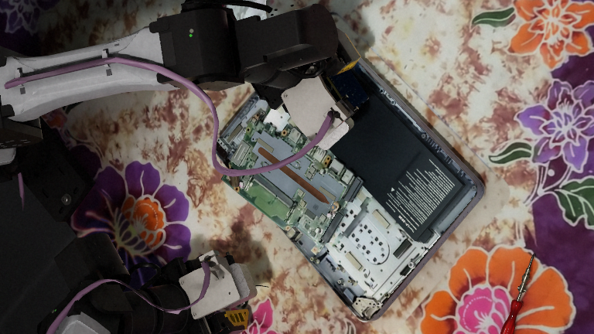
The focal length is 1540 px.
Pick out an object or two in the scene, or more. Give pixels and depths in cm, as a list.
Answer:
- green motherboard (256, 183): 182.7 cm
- red screwdriver (517, 305): 166.8 cm
- silver heatsink (317, 197): 177.3 cm

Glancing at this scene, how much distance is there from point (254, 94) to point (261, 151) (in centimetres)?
7.2

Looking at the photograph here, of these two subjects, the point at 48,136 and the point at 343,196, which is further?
the point at 48,136

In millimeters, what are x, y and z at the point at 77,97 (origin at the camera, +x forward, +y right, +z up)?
(1578, -225, 71)

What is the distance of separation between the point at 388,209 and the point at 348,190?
2.11 inches

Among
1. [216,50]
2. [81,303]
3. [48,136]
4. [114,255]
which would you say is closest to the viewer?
[216,50]

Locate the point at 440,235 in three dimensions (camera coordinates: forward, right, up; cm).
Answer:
(170.9, 15.9, -7.6)

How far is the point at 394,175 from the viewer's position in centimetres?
173.1

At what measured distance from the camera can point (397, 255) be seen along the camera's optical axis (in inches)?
68.18

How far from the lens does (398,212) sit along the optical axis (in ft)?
5.665

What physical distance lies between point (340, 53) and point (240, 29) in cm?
16.0

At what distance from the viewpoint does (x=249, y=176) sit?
183.4cm

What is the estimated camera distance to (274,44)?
60.86 inches

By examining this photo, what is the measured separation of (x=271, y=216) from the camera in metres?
1.812

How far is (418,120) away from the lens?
173.1 centimetres

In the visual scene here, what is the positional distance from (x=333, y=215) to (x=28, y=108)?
387mm

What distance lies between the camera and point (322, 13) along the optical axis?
1571mm

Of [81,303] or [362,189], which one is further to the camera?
[362,189]
